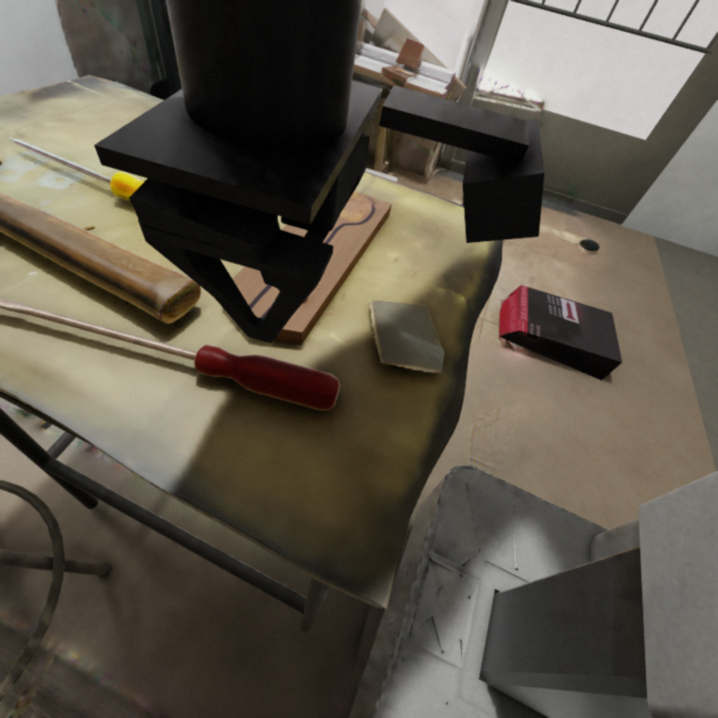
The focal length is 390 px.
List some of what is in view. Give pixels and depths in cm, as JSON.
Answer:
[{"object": "flat grey sheet", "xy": [394, 322], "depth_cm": 30.8}, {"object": "red handled screwdriver", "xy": [295, 378], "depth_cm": 24.4}, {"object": "yellow handled screwdriver", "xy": [124, 185], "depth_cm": 34.9}]

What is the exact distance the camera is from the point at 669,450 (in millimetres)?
1153

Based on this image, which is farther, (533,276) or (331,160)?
(533,276)

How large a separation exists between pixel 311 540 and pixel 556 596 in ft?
1.304

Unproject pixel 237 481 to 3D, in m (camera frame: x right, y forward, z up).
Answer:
(-0.070, 0.224, -0.071)

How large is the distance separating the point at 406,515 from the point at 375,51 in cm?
193.0

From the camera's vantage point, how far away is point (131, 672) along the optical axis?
683 mm

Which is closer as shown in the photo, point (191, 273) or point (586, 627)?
point (191, 273)

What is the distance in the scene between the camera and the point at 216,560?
1.970ft

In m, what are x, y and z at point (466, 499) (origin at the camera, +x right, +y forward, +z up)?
(0.197, 0.703, -0.256)

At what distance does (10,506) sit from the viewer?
2.715ft

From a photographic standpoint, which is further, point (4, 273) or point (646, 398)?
point (646, 398)

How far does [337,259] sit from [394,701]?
0.577m

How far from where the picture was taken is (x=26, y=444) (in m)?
0.610

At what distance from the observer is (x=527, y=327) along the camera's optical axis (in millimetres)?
1243

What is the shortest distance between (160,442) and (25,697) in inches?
31.45

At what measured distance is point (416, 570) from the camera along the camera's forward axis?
2.039 ft

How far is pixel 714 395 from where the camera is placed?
132.5cm
